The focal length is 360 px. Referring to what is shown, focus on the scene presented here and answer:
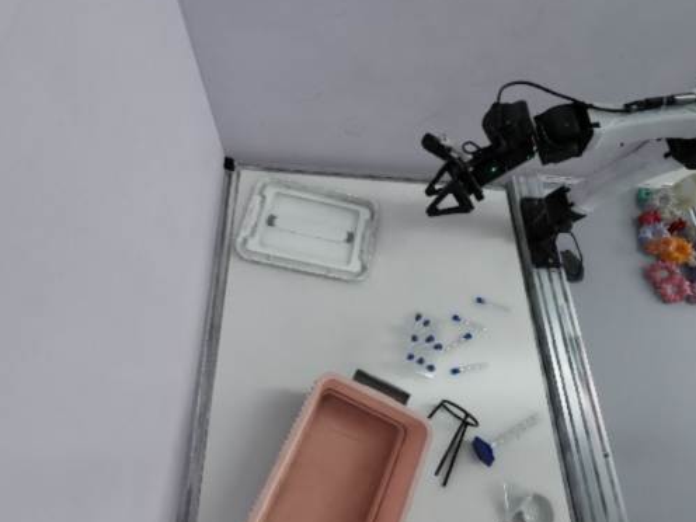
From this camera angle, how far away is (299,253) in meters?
0.829

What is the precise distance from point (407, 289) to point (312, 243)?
0.247 m

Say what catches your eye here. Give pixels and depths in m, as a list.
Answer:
- white box lid [295, 228]: 0.851 m
- clear graduated cylinder [510, 434]: 0.694 m
- clear funnel [515, 501]: 0.629 m

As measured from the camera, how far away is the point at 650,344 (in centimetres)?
84.0

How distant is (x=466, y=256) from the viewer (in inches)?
34.62

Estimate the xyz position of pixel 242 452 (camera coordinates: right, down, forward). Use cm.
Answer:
(-19.3, 35.3, 66.1)

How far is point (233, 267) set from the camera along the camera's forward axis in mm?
802

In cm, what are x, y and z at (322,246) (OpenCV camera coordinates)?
(-5.9, -3.4, 84.3)

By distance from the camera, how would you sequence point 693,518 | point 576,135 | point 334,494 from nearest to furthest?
point 576,135, point 334,494, point 693,518

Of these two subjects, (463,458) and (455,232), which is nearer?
(463,458)

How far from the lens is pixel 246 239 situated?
82.6cm

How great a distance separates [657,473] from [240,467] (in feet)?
2.847

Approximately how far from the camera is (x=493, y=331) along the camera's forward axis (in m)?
0.807

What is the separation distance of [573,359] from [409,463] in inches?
18.73

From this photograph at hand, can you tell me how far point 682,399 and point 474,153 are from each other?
2.567ft

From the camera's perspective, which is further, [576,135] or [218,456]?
[218,456]

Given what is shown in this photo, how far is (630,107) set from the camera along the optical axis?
21.31 inches

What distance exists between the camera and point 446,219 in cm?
91.6
